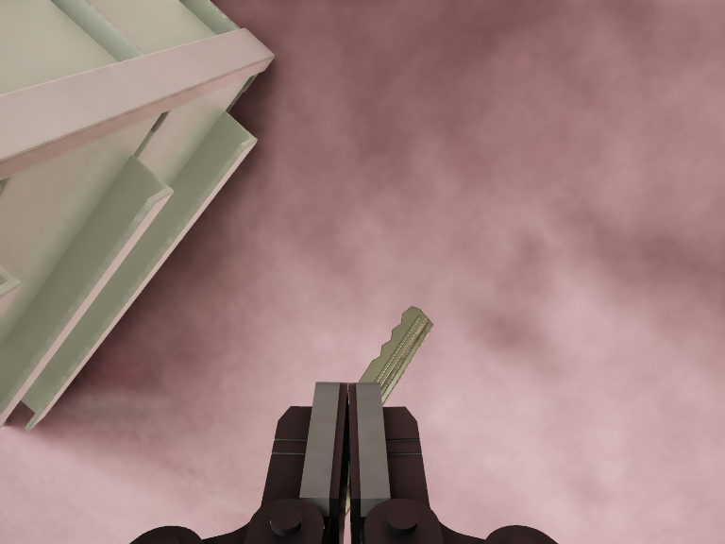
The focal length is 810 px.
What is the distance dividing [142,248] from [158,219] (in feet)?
0.046

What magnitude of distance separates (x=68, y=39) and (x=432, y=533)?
0.143 meters

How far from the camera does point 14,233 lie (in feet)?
0.587

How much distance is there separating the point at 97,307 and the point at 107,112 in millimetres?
150

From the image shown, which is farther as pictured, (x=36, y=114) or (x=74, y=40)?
(x=74, y=40)

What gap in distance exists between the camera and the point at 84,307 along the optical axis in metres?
0.228

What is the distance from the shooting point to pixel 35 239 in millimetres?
195

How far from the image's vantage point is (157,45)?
221mm

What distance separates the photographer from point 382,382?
0.681 feet

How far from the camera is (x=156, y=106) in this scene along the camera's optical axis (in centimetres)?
18.8

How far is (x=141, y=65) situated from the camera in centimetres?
19.2

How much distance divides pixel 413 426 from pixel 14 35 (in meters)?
0.122

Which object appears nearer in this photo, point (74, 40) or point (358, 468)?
point (358, 468)

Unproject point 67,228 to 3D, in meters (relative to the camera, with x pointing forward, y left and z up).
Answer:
(0.210, 0.077, 0.011)

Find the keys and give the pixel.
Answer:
[405,352]

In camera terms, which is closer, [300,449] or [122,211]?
[300,449]

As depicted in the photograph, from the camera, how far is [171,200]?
0.277 metres

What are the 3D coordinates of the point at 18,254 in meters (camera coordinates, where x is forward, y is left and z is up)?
(0.192, 0.082, 0.004)
